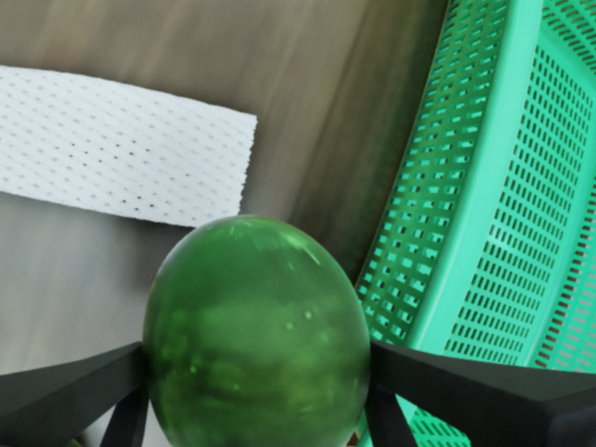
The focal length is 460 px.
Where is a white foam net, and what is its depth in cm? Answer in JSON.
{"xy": [42, 104], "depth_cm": 19.1}
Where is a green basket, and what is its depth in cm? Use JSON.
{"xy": [465, 241], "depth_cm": 14.4}
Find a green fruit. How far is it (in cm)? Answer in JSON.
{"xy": [282, 309], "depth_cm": 8.9}
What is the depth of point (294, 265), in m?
0.095
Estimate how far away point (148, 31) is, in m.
0.211
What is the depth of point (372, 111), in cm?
24.8
